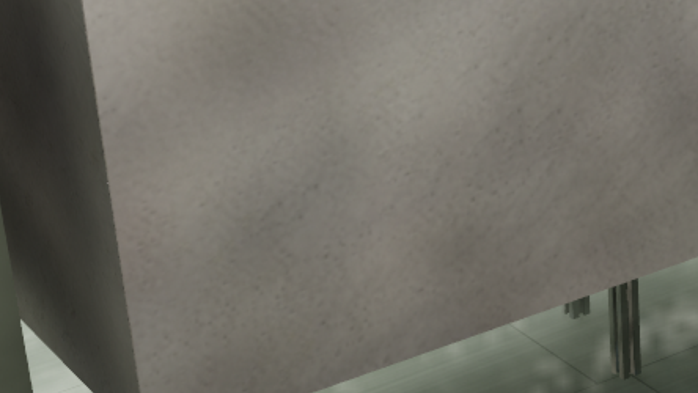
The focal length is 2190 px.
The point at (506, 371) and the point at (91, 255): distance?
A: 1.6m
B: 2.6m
A
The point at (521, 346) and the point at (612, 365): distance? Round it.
0.2m
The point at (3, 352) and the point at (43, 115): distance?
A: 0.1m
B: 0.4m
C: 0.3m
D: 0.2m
C
